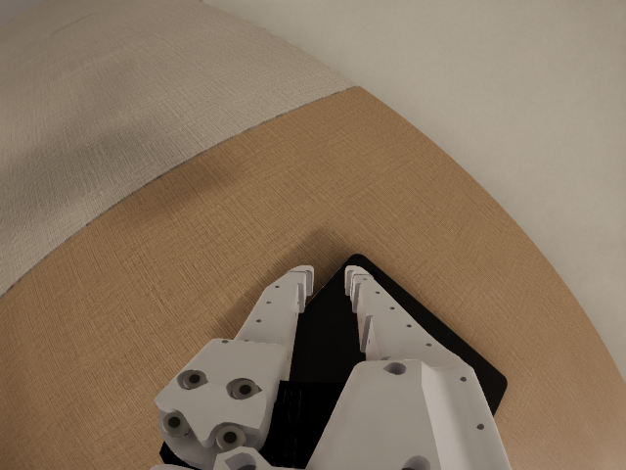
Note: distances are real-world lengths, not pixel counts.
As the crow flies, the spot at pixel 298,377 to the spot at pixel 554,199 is 27.5 cm.
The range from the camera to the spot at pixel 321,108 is 27.2 cm.
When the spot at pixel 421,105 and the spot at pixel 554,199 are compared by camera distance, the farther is the spot at pixel 421,105.
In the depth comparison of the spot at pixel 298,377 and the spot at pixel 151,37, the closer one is the spot at pixel 298,377.
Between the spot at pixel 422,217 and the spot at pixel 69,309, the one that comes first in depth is the spot at pixel 69,309.
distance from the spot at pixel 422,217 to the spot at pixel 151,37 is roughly 45.1 cm
